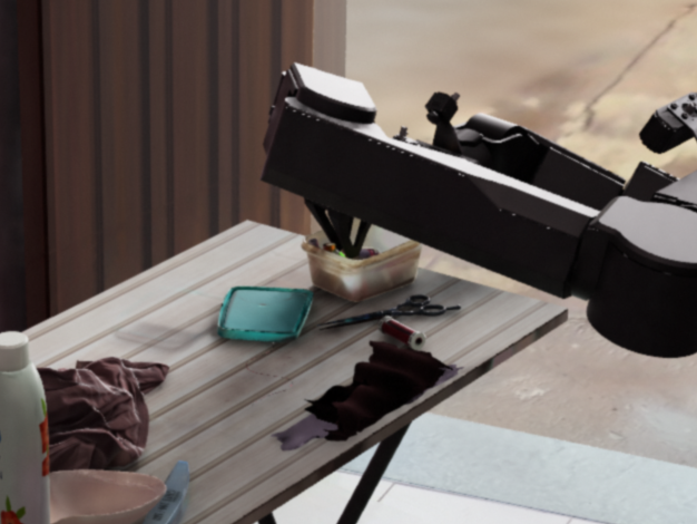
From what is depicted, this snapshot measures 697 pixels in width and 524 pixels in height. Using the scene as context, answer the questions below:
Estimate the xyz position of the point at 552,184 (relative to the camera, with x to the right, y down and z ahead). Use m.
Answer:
(0.244, -0.092, 3.137)

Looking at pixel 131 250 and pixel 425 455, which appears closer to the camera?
pixel 131 250

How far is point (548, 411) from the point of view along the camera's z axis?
4807 millimetres

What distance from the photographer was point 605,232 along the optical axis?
2480 millimetres

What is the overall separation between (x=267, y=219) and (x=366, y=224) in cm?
95.8

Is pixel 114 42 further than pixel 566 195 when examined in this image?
Yes

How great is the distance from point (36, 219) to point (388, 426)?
0.754 meters

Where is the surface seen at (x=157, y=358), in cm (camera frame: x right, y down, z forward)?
(-20.4, 10.3, 280.9)

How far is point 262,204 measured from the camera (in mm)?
3895

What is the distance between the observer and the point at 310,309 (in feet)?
9.638

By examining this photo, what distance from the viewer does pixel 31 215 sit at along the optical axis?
325.6 centimetres

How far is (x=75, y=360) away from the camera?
110.24 inches

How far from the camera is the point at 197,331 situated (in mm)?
2876

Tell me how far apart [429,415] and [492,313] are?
1498mm

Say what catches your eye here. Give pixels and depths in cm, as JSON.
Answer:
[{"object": "red thread spool", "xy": [413, 341], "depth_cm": 283.1}, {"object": "teal plastic lid", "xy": [285, 317], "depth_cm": 289.2}]

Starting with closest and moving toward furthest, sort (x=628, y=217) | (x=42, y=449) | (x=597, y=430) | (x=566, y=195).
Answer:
(x=42, y=449) → (x=628, y=217) → (x=566, y=195) → (x=597, y=430)

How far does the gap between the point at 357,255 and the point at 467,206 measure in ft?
1.573

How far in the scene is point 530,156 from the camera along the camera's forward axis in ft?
10.298
